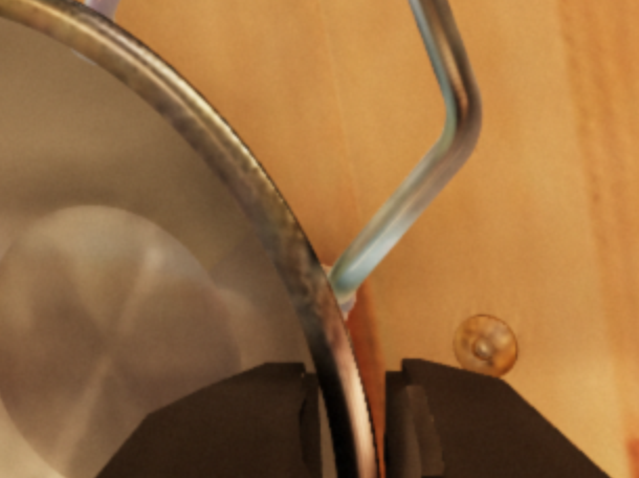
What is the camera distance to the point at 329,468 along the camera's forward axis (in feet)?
0.418

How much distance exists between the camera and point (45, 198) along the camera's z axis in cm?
14.5

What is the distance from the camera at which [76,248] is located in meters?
0.145

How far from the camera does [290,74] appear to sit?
0.493 ft

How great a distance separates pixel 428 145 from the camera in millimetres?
144

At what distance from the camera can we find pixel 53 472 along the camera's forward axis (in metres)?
0.154

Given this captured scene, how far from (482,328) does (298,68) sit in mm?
40

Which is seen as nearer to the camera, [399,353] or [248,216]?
[248,216]

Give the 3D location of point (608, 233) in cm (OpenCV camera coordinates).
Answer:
(3.4, -0.1, 13.7)

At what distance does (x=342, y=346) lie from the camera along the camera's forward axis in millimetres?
99

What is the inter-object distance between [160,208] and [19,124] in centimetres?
2.0

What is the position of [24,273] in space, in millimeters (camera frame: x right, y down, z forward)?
(-38, 4, 149)

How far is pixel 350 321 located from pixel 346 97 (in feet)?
0.096

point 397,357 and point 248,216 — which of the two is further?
point 397,357

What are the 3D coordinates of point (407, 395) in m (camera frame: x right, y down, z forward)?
(0.007, 0.013, 0.099)

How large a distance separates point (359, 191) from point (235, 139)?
0.169 ft

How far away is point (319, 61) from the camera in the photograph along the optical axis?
0.148m

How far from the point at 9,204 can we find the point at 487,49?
6.2 centimetres

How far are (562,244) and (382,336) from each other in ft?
0.089

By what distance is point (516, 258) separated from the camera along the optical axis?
0.467 ft
